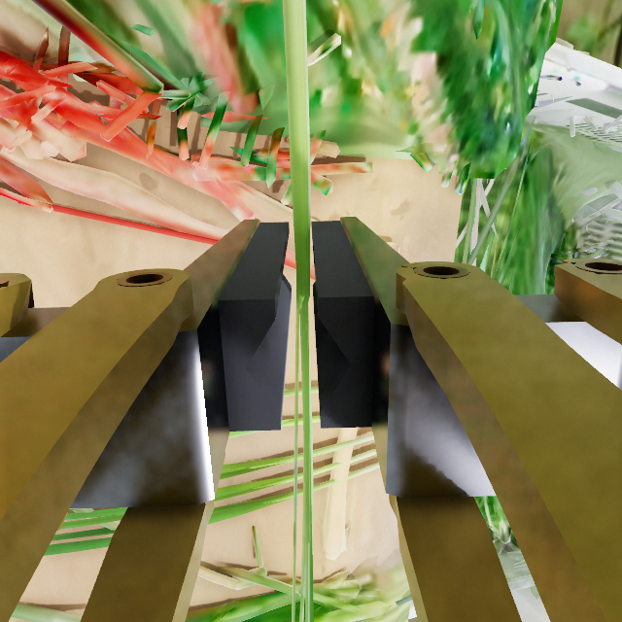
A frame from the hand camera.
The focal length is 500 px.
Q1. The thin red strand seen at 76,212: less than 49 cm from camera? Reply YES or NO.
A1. YES

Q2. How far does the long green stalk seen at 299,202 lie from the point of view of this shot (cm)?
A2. 11.7

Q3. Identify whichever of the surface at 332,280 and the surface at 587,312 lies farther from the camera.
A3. surface at 332,280

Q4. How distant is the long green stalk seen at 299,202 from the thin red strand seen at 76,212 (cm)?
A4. 19.3

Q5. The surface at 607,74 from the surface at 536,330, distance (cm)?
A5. 58.6

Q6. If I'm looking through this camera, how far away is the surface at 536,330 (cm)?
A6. 3.8

